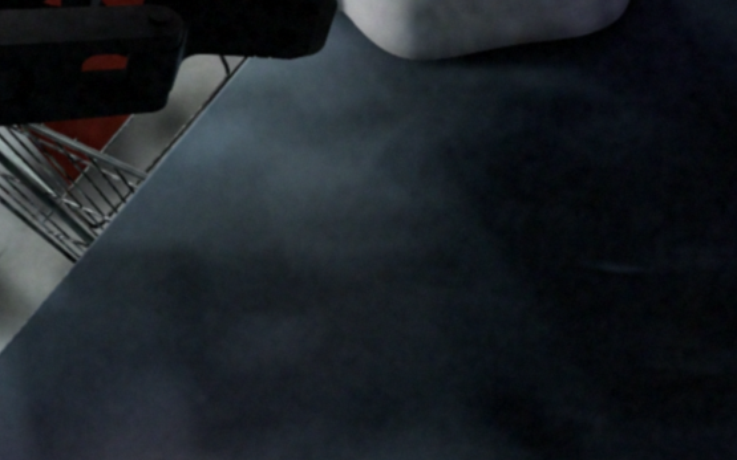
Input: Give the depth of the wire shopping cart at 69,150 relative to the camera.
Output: 124.2 cm from the camera.
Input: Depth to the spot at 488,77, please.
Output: That's 42.1 cm.
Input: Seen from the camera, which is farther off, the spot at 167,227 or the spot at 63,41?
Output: The spot at 167,227, it's more distant.
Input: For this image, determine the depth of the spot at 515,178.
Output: Depth: 39.6 cm.
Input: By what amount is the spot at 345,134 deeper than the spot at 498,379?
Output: 5.6 cm more distance.
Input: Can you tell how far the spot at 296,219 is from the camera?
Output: The spot at 296,219 sits about 39.3 cm away.
